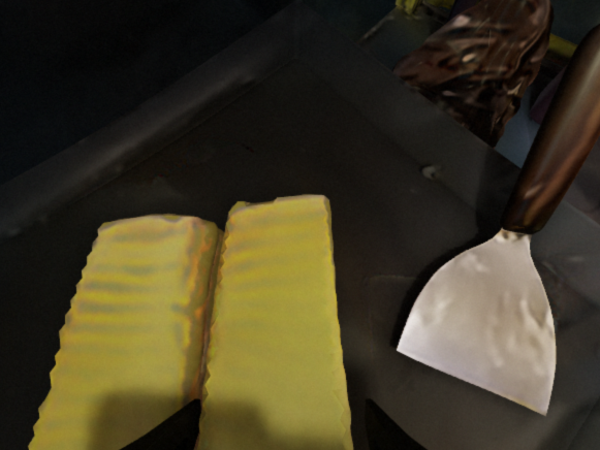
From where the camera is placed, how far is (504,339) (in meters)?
0.150

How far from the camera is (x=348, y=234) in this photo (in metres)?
0.188

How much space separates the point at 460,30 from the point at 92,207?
1.064 feet

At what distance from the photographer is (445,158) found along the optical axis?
0.194 m

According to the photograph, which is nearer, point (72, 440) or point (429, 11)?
point (72, 440)

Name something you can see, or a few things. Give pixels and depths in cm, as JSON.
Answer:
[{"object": "metal scraper", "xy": [453, 325], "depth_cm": 15.3}]

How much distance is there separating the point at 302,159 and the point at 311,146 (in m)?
0.015

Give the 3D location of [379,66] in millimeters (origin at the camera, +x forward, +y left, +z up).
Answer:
(206, -67, 135)

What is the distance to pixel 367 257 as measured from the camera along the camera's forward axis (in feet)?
0.597

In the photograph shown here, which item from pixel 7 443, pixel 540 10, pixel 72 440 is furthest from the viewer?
pixel 540 10

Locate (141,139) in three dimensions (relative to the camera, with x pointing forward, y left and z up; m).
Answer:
(0.206, 0.131, 0.071)

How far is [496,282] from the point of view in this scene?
0.158 meters

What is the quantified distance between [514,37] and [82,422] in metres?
0.369

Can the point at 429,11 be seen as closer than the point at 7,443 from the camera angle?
No

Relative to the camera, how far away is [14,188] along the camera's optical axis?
0.607 feet

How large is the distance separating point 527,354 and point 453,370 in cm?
4.5

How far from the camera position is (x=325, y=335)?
120mm

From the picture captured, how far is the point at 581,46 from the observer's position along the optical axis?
12.0 cm
